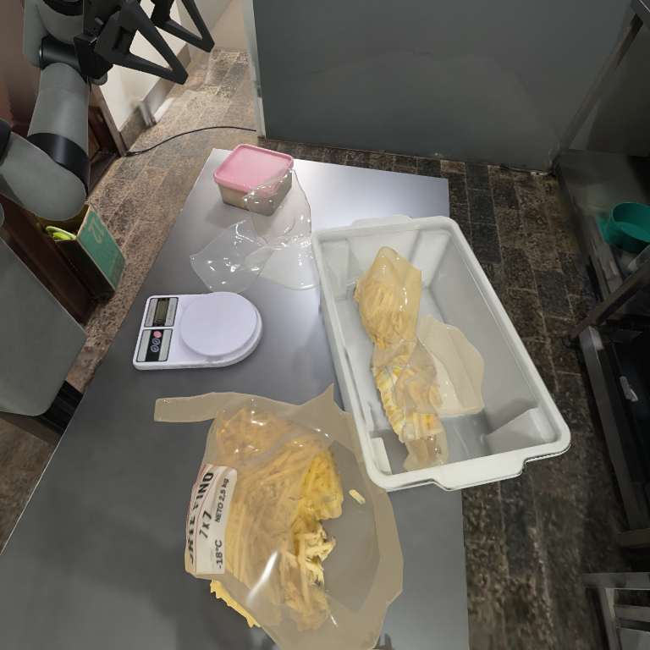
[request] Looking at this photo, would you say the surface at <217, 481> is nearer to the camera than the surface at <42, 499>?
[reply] Yes
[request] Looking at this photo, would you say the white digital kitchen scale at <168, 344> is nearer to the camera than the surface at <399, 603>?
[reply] No
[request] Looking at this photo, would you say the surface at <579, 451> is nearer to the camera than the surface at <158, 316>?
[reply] No
